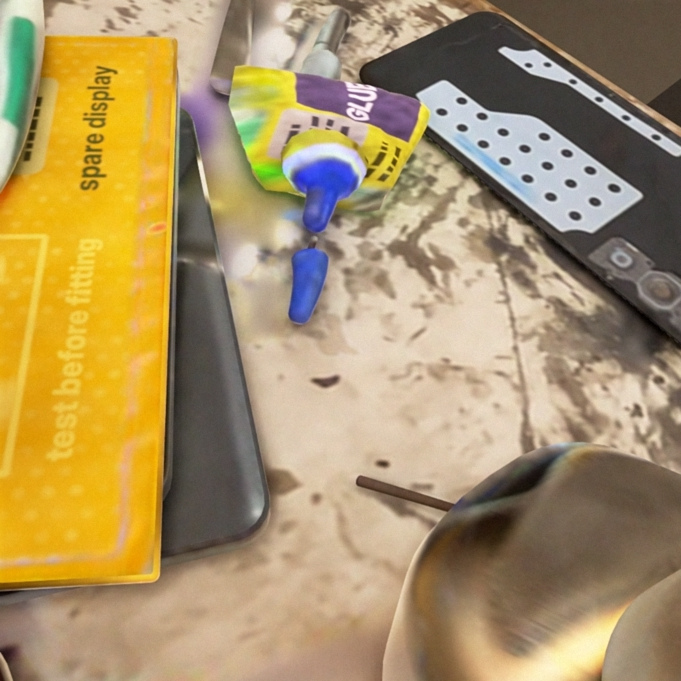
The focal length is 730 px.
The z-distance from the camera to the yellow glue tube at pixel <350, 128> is 22 centimeters.
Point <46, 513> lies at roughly 14 centimeters from the camera.
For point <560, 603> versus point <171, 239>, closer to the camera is point <560, 603>.
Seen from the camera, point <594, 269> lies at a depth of 22 centimeters.
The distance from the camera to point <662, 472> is 9 centimeters.
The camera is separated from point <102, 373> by 16 centimeters.
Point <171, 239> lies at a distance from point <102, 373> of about 4 centimeters.
